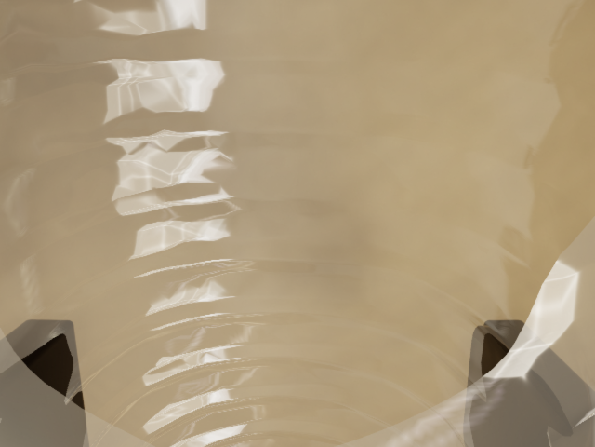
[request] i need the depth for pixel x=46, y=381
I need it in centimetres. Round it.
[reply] 6 cm
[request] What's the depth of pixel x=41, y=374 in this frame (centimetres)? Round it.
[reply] 6 cm
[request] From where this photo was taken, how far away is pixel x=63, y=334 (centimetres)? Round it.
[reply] 6 cm
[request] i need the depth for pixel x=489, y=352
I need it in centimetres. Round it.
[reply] 6 cm
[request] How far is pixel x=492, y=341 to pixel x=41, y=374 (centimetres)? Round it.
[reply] 6 cm
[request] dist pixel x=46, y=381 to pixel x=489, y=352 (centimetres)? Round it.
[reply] 6 cm
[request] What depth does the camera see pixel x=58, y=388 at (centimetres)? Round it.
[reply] 6 cm
